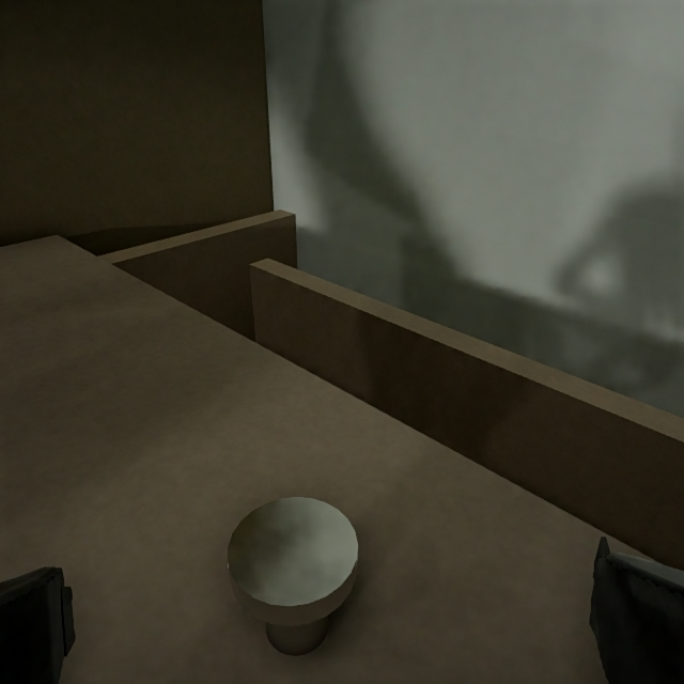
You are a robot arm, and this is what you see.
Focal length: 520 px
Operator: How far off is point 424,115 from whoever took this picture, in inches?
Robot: 11.8
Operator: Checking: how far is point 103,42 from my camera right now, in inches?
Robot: 11.3
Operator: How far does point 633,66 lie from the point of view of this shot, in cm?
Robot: 22.4
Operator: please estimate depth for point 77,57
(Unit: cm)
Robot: 28.1
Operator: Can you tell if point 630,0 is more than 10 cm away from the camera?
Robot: yep
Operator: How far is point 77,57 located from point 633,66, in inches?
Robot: 10.8
